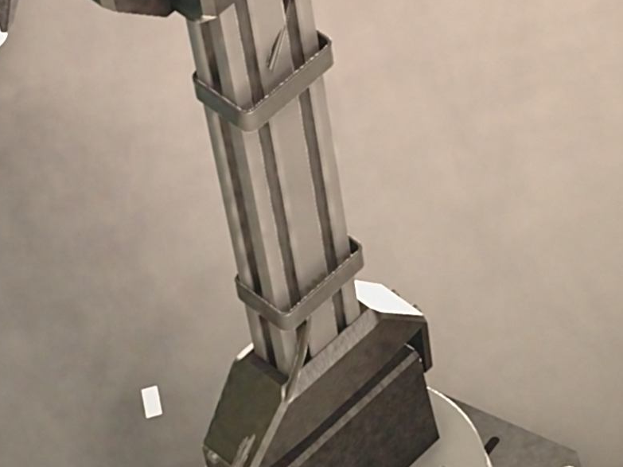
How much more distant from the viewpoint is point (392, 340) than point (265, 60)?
16.2 cm behind.
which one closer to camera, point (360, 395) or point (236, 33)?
Point (236, 33) is nearer.
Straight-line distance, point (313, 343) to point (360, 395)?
About 6.1 cm apart.
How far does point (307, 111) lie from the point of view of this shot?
Roughly 101.3 cm from the viewpoint.
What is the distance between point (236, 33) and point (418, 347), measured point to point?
Roughly 25.0 cm in a straight line.
